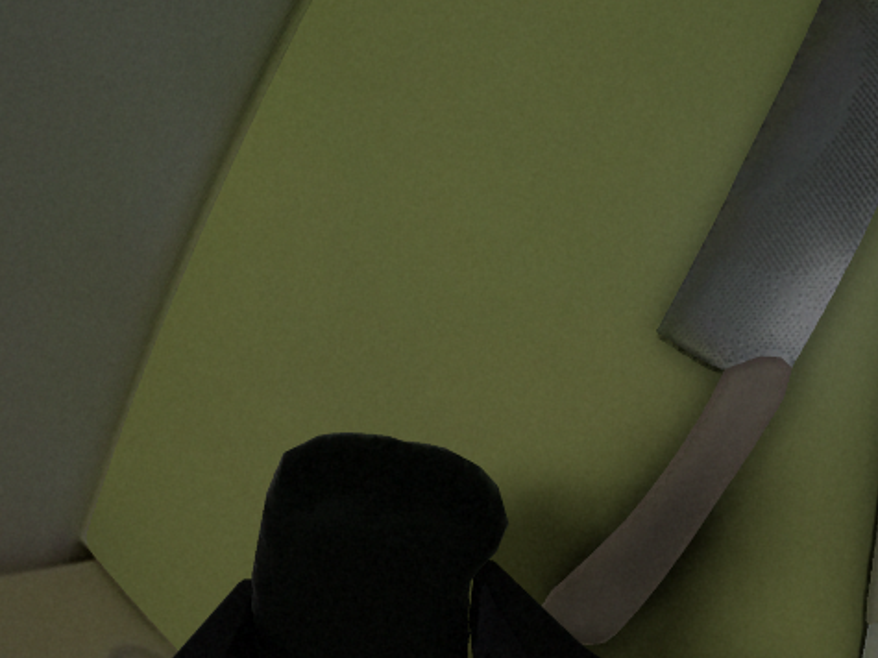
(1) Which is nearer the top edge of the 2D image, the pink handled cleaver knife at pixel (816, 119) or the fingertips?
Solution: The pink handled cleaver knife at pixel (816, 119) is nearer the top of the 2D image than the fingertips.
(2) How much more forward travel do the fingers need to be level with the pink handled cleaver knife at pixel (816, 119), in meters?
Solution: The pink handled cleaver knife at pixel (816, 119) is 0.127 m ahead.
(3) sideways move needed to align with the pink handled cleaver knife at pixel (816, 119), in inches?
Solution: Just about 6.2 in to the right.
